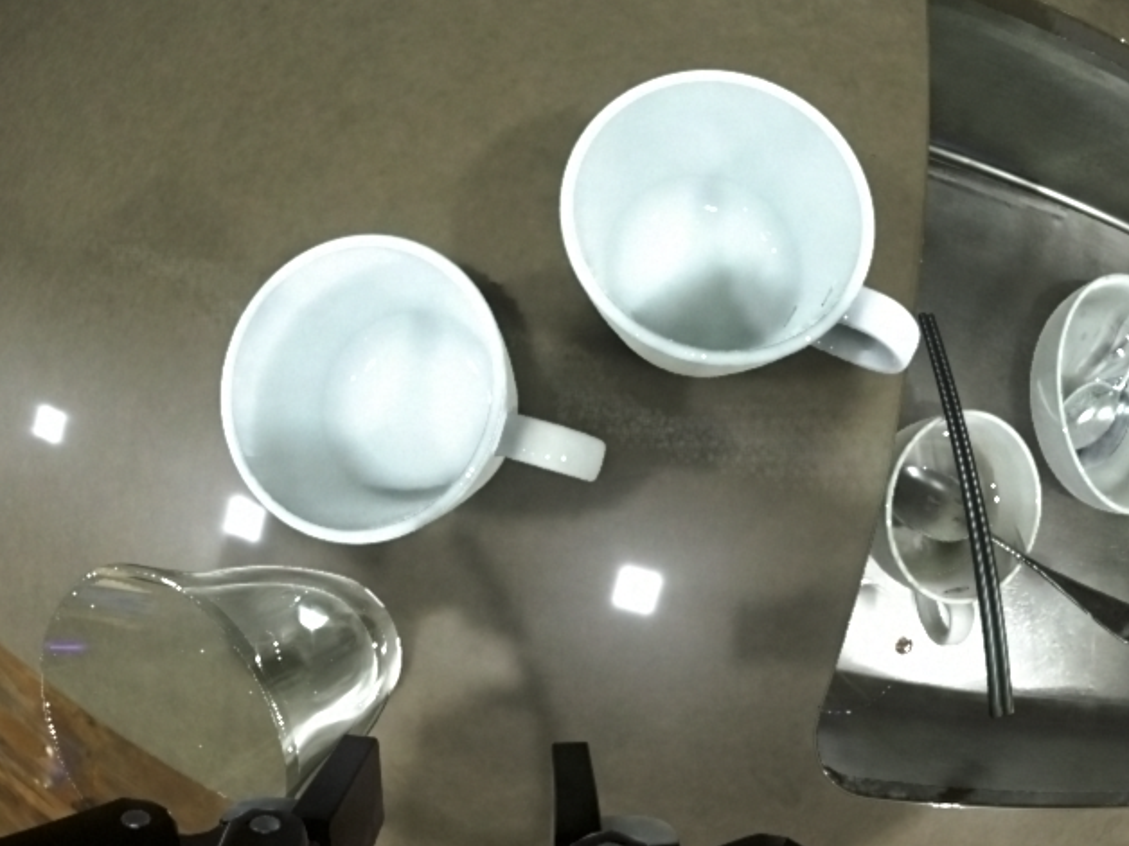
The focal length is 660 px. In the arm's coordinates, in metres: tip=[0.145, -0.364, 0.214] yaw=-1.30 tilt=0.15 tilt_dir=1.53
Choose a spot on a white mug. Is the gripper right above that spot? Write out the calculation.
White mug: pixel (324, 363)
Where the gripper would land: (542, 648)
Offset right in the image ≈ -0.078 m
Offset up in the image ≈ 0.105 m
Image right, in the arm's axes = (cos(yaw), sin(yaw)) = (cos(-1.30), sin(-1.30)) = (0.267, -0.964)
Image up, in the arm's axes = (-sin(yaw), cos(yaw)) = (0.964, 0.267)
Move = offset right · image right + offset up · image up = -0.078 · (0.267, -0.964) + 0.105 · (0.964, 0.267) = (0.080, 0.103) m
New position = tip + move = (0.145, -0.364) + (0.080, 0.103) = (0.225, -0.261) m
Length of the move = √(0.080² + 0.103²) = 0.130 m
Lined up (within 0.02 m)? 0.130 ≥ 0.02, so no
